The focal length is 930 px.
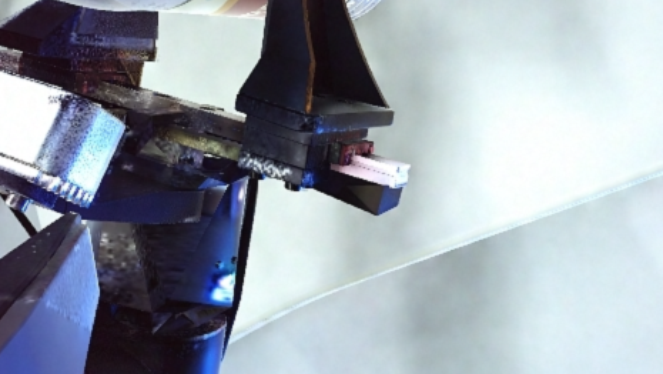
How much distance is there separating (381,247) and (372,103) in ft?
0.417

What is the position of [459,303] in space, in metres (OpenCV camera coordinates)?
(0.066, 0.060, 0.475)

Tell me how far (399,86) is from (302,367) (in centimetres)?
20.5

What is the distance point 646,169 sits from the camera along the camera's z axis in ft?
1.143

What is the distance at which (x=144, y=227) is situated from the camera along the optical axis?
12.11 inches

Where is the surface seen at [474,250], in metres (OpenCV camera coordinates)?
(0.072, 0.032, 0.468)

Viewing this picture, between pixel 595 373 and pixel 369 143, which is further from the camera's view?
pixel 595 373

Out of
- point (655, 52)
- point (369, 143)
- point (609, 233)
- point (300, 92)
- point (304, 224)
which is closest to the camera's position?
point (300, 92)

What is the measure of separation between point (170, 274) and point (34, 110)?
0.309 feet

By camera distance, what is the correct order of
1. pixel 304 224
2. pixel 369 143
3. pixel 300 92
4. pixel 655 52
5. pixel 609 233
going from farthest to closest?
pixel 304 224 > pixel 609 233 > pixel 655 52 > pixel 369 143 > pixel 300 92

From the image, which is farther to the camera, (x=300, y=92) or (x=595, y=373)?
(x=595, y=373)

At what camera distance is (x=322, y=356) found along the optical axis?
539 mm

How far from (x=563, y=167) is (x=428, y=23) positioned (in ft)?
0.294

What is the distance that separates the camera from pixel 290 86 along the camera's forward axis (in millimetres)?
276

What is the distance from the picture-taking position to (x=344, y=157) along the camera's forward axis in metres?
0.286

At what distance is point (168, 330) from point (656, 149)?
0.190 m

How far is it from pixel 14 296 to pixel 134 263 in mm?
216

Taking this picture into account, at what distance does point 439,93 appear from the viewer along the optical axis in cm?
40.6

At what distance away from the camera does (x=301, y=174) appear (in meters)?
0.277

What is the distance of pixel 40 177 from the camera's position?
229mm

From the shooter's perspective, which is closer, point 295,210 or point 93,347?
point 93,347

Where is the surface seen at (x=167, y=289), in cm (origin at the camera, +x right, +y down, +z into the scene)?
(-5.4, 3.4, 31.1)

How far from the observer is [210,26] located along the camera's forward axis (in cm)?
49.7
